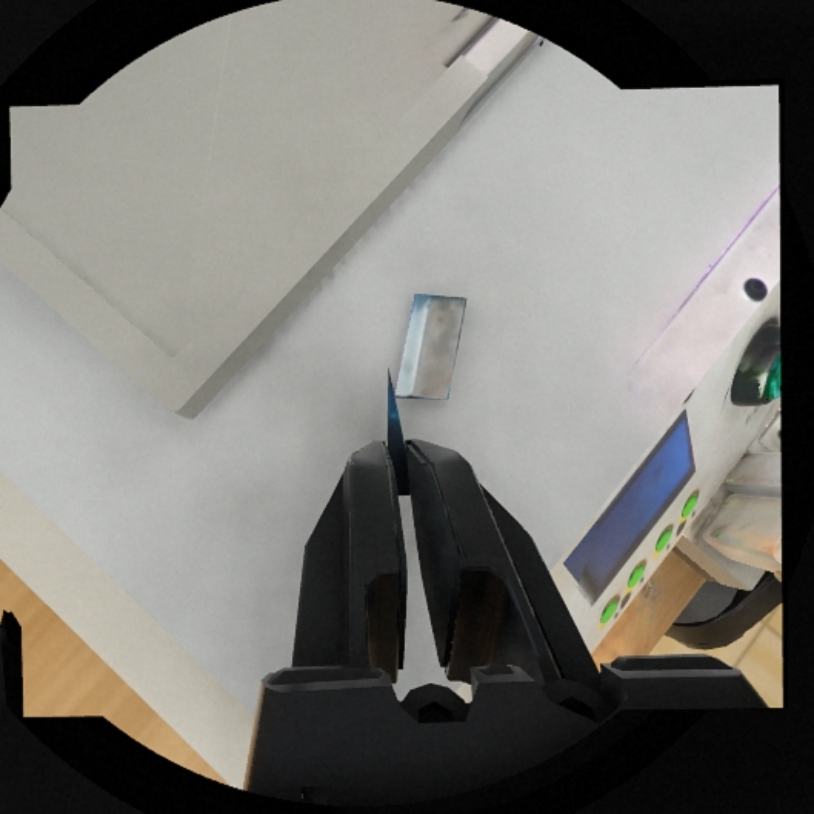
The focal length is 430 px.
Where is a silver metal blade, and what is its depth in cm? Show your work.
Location: (428, 356)
Endpoints: (421, 398), (440, 295)
Span in the image = sqrt((440 - 421)^2 + (398 - 295)^2) = 105 px
Real span ≈ 3.7 cm
Depth = focal length * real span / span in the image = 430 * 3.7 / 105 = 15.2 cm
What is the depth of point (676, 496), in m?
0.200
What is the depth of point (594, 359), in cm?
15.0
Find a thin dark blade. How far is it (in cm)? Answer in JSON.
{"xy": [400, 468], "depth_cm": 10.7}
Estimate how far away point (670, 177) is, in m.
0.159
